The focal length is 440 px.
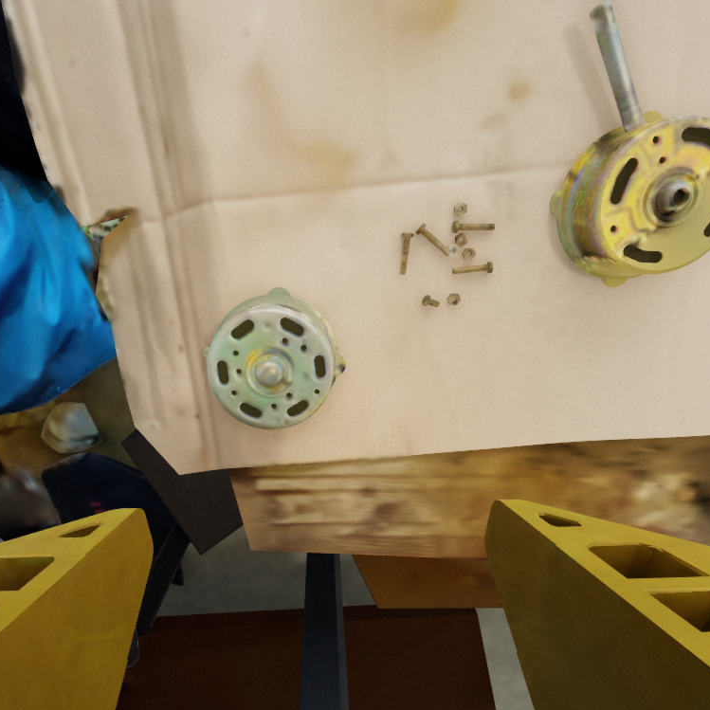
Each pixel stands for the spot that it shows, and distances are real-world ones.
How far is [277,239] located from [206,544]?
59.5cm

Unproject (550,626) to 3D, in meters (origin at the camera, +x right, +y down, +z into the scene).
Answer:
(0.032, 0.045, 0.071)

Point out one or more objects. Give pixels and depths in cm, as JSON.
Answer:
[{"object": "gold motor housing", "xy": [644, 224], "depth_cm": 25.3}]

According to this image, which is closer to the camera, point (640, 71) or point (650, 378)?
point (640, 71)

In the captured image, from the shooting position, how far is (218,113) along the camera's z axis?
0.827 feet

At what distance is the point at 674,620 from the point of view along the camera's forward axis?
0.169 feet

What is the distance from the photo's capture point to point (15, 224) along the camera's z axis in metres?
0.546

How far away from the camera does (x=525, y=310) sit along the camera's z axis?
0.291 meters

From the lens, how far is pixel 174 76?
24.6 centimetres

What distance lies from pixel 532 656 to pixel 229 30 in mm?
296

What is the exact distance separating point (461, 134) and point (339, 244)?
0.088 m

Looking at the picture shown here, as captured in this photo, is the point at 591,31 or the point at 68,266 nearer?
the point at 591,31

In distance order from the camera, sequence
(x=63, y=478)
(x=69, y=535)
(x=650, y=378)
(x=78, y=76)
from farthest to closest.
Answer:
(x=63, y=478) > (x=650, y=378) > (x=78, y=76) > (x=69, y=535)

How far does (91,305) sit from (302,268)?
560 millimetres

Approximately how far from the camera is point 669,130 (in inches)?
9.60

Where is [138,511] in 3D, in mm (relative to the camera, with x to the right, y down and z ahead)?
(-44, 32, 82)

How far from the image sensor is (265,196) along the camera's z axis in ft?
0.864

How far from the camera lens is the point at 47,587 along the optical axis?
53 mm
